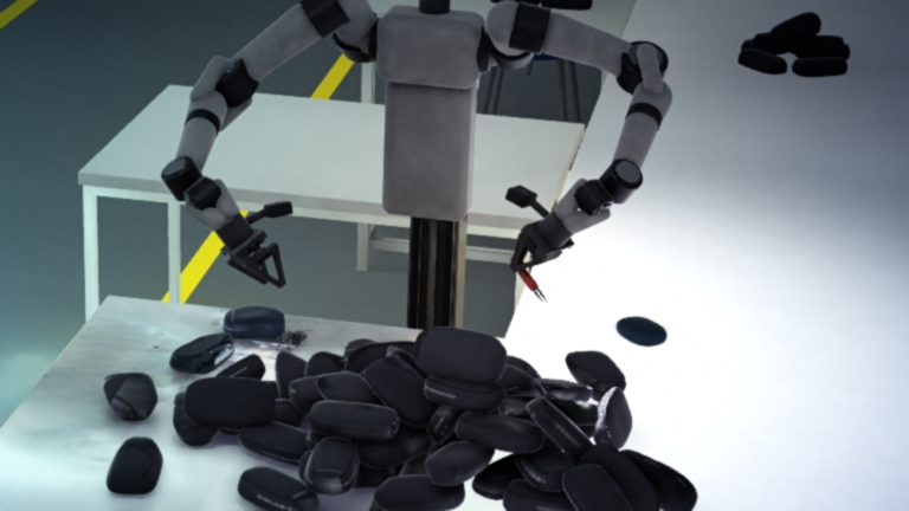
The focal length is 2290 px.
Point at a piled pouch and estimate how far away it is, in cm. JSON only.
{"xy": [443, 395], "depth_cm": 365.0}
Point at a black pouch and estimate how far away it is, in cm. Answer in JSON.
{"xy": [274, 441], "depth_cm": 372.7}
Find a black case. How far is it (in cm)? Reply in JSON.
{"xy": [214, 354], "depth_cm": 405.6}
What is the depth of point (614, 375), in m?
3.96
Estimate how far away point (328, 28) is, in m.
4.30
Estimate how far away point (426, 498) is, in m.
3.53
